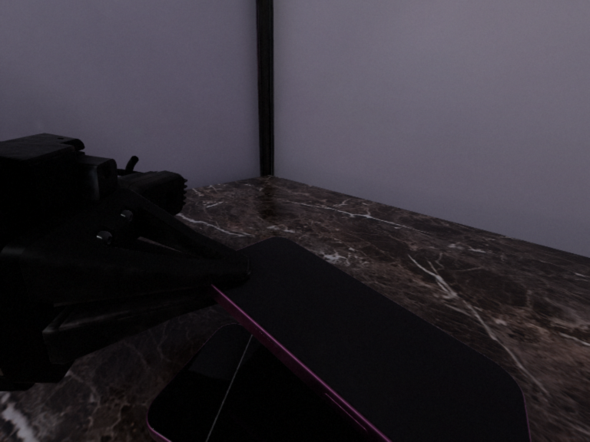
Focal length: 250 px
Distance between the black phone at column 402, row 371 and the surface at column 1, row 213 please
16.0 centimeters
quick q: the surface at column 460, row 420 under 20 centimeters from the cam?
yep
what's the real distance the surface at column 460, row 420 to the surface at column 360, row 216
35.2 centimeters
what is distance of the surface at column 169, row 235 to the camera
13.5 centimeters
